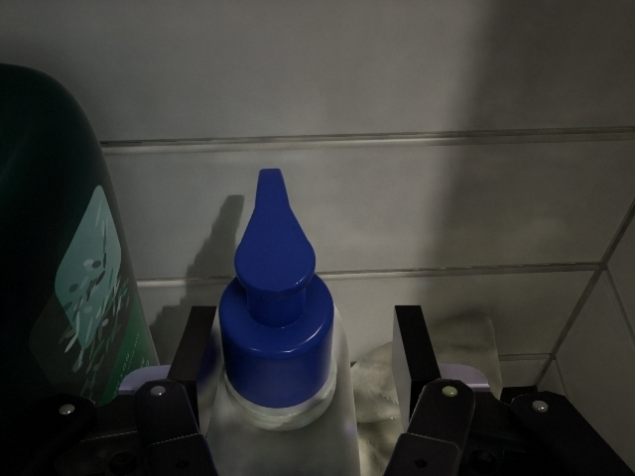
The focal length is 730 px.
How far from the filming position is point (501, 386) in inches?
12.33

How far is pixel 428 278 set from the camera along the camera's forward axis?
0.297 metres

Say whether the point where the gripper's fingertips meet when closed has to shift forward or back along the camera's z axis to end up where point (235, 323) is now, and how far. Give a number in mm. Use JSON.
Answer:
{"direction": "back", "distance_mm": 26}

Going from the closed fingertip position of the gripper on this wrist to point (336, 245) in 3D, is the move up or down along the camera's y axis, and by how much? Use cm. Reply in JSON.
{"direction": "up", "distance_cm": 2.3}

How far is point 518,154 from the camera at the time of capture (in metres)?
0.243

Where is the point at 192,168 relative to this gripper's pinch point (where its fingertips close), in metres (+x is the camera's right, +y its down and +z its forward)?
(-0.038, -0.049, 0.028)

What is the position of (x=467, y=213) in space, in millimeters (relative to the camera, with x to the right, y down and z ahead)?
(55, -9, 266)

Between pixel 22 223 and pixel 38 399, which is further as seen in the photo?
pixel 38 399

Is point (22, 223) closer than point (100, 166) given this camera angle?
Yes

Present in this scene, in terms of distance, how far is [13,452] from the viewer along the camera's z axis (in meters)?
0.144

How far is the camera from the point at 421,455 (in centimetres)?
13.7

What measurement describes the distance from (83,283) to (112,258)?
0.020m

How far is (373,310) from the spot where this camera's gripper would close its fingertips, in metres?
0.107

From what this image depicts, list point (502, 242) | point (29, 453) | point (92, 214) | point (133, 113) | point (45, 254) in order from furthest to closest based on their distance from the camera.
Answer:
point (502, 242)
point (133, 113)
point (92, 214)
point (45, 254)
point (29, 453)

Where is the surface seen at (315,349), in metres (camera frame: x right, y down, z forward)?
(-0.001, 0.028, 0.185)

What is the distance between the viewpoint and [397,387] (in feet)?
0.652

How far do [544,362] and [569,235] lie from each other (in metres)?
0.103

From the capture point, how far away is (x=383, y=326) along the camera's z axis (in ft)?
1.065

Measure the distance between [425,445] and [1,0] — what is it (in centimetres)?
15.0

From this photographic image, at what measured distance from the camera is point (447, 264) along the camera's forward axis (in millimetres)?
290

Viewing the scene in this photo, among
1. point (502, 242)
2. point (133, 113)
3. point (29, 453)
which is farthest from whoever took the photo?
point (502, 242)

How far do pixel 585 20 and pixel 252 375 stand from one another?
13.3cm

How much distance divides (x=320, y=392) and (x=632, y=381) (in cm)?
13.7

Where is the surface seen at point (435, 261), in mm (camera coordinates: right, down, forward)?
(46, 9, 288)

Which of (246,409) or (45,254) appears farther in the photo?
(246,409)

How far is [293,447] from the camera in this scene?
20.8 centimetres

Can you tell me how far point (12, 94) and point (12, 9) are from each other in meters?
0.030
